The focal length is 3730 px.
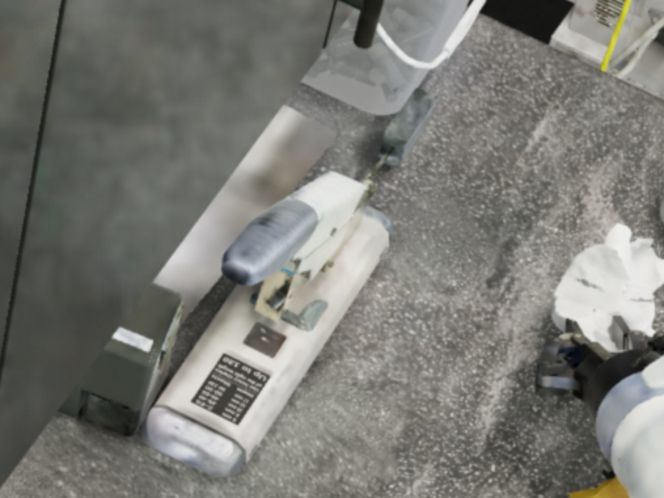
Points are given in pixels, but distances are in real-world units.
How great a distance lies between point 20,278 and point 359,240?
1192 mm

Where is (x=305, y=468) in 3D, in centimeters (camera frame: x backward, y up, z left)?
(-290.4, -17.1, 2.0)

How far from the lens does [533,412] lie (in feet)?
9.782

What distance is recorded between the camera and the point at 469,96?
3.196 metres

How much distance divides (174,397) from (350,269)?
0.206m

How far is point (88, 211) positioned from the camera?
75.69 inches

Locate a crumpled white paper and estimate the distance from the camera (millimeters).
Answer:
[600,288], 2968 millimeters

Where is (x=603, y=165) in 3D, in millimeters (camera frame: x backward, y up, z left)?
(-3170, 70, -230)

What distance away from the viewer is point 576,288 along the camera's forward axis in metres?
2.979

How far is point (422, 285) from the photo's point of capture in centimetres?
304.8

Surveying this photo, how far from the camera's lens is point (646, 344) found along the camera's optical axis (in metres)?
2.879

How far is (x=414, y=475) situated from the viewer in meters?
2.919

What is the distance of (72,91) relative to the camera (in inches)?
70.33

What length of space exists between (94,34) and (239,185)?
1305 millimetres

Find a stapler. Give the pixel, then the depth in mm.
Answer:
(195,426), 2881 mm
